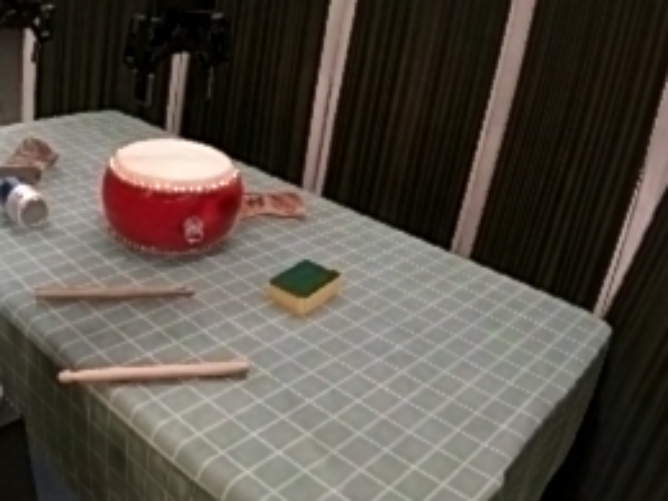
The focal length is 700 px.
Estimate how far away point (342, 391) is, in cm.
85.2
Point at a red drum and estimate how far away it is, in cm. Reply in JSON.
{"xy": [152, 183], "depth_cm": 101.4}
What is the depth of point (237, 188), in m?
1.117
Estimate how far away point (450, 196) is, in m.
1.631
